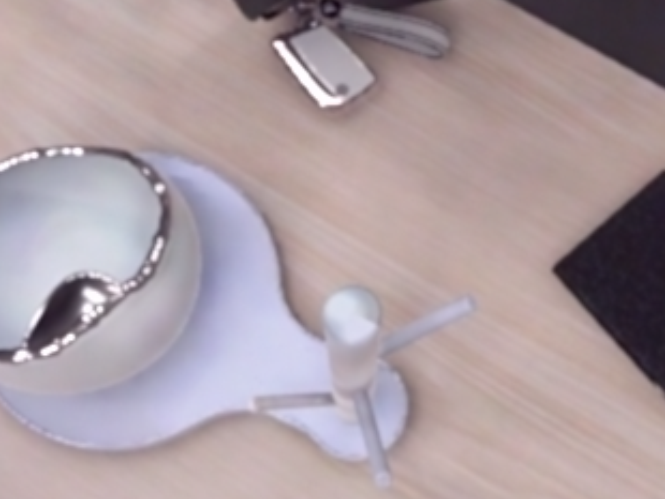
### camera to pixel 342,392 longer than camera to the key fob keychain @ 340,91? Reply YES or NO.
NO.

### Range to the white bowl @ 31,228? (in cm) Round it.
Measured from the camera, the white bowl @ 31,228 is 65 centimeters away.

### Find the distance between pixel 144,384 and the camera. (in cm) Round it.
Pixel 144,384 appears at a camera distance of 64 centimeters.

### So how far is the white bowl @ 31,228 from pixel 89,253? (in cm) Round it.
The white bowl @ 31,228 and pixel 89,253 sit about 3 centimeters from each other.

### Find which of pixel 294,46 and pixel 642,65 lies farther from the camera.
Of the two, pixel 294,46 and pixel 642,65, the farther is pixel 642,65.

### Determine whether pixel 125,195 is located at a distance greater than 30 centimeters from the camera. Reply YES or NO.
YES.

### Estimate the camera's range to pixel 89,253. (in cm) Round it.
The distance between the lens and pixel 89,253 is 65 centimeters.

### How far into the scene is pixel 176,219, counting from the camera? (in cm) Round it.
Pixel 176,219 appears at a camera distance of 58 centimeters.

